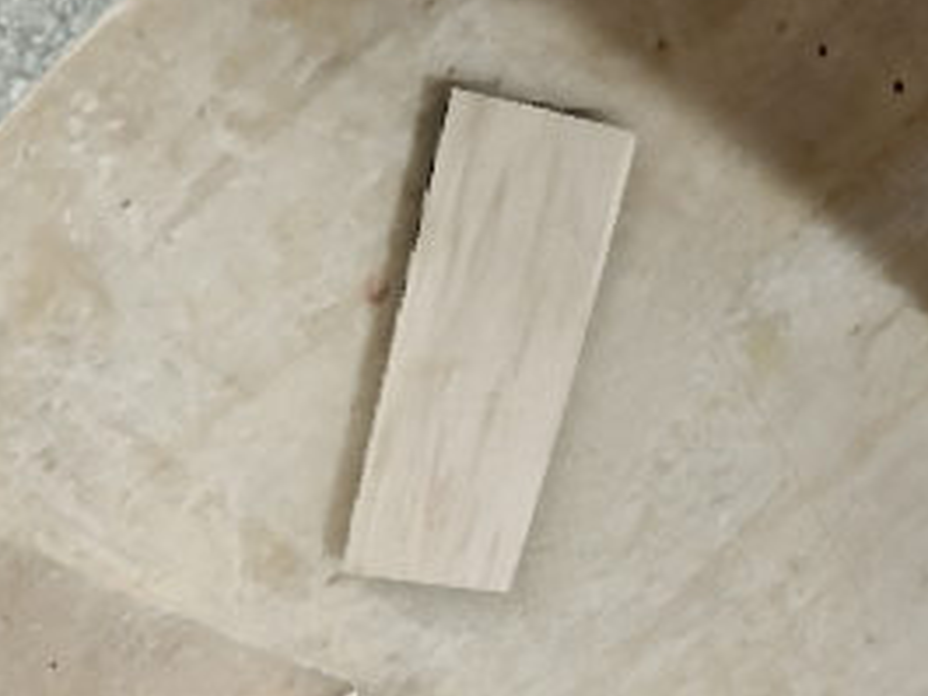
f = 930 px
Is the wood block @ [506, 173] more than 31 mm in width?
Answer:
yes
Range to the wood block @ [506, 173]?
Answer:
258 mm
